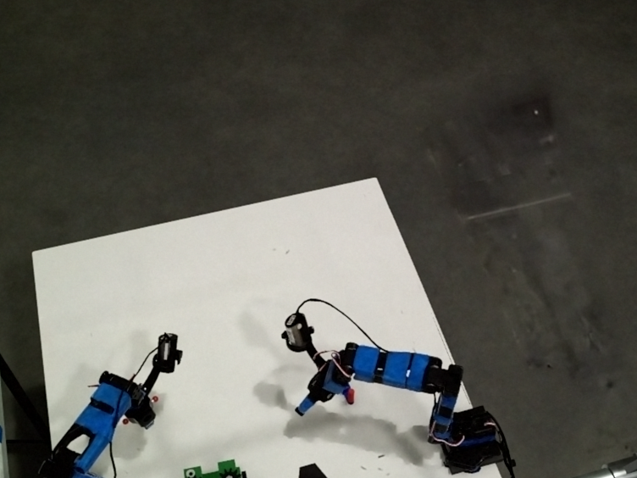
Tell me the distance from the viewpoint to the surface at (516, 386). Report lengths in metres.
=> 2.43
Q: distance between the surface at (533, 215) and the surface at (440, 258) (metres)?
=> 0.37
Checking: how far is the surface at (451, 213) from my camera right now (metres)?
=> 2.80
What's the camera's distance to the surface at (473, 196) (metres)?
=> 2.85
Straight-line distance, the surface at (451, 213) to the surface at (473, 196) (metres)?
=> 0.11
